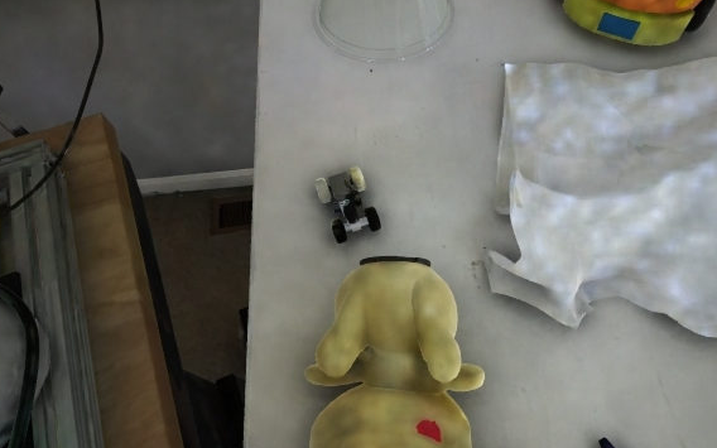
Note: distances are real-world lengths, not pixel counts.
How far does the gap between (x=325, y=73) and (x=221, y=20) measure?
34.33 inches

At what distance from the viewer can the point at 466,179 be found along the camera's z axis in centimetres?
25.1

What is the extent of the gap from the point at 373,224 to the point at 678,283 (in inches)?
5.83

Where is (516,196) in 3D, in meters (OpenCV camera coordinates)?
(0.071, -0.012, 0.200)

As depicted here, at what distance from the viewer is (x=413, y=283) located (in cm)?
17.4

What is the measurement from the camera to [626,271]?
0.704ft

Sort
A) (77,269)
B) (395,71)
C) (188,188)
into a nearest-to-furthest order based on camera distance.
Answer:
1. (395,71)
2. (77,269)
3. (188,188)

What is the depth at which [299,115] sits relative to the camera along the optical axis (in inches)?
11.13

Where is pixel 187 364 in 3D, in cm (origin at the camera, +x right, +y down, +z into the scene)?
(-46.0, 38.1, 131.4)

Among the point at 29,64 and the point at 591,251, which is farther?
the point at 29,64

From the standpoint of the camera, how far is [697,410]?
186 mm

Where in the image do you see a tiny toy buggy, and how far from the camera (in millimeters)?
[342, 192], 239 millimeters

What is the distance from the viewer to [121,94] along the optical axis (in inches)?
47.94

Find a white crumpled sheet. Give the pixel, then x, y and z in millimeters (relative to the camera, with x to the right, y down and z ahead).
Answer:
(625, 168), at (141, -30, 234)

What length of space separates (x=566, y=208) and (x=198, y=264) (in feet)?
4.531

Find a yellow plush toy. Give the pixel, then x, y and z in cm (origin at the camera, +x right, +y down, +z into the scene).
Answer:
(393,338), at (1.3, 4.1, 16.7)

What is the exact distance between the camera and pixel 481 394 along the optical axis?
19.9 centimetres

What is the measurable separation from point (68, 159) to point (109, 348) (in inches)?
9.71

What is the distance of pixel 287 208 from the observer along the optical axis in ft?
0.831

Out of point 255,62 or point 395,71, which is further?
point 255,62
